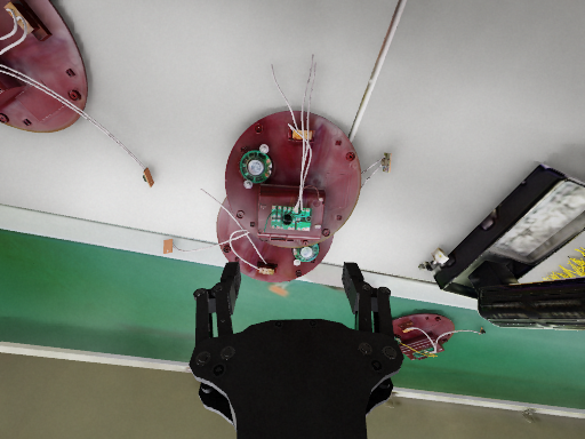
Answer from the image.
deeper object, the spot at (129,378) vs the open rectangular box at (504,255) - The spot at (129,378).
farther target (the spot at (71,400), the spot at (287,328)) - The spot at (71,400).
the spot at (146,249) camera depth - 30.4 cm.
the spot at (151,270) distance from viewpoint - 33.1 cm.
measured distance the spot at (71,400) to the open rectangular box at (504,255) - 72.1 cm.
